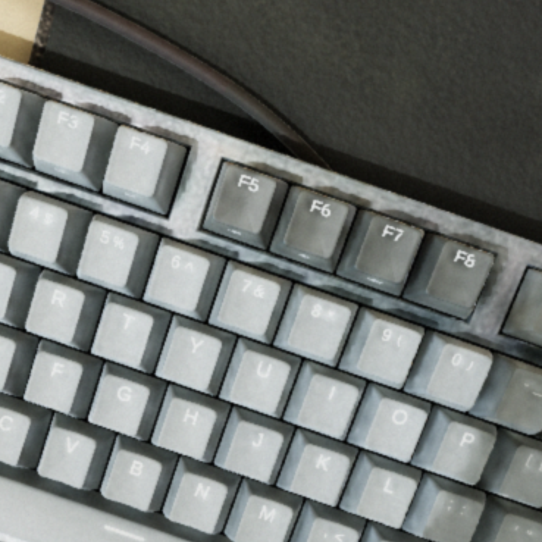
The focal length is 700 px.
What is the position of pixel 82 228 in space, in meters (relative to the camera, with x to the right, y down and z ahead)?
(-0.050, -0.011, 0.189)

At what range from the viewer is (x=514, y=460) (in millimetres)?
183

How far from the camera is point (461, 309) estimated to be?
18.2 cm

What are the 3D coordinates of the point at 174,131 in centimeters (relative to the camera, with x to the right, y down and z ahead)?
(-2.6, -3.6, 19.0)

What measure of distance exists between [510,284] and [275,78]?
91 mm

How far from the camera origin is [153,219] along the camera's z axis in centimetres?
19.2

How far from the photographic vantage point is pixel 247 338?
0.656 feet

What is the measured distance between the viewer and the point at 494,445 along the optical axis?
19.2 centimetres

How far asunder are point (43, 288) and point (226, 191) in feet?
0.18

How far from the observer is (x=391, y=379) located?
182 millimetres

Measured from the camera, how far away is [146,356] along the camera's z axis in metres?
0.19

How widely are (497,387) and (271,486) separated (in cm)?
6.8

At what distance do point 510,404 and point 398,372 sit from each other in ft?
0.10

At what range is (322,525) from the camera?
0.613ft

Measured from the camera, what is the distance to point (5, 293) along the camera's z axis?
0.603 feet

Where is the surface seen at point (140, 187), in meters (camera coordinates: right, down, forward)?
(-0.033, -0.021, 0.180)
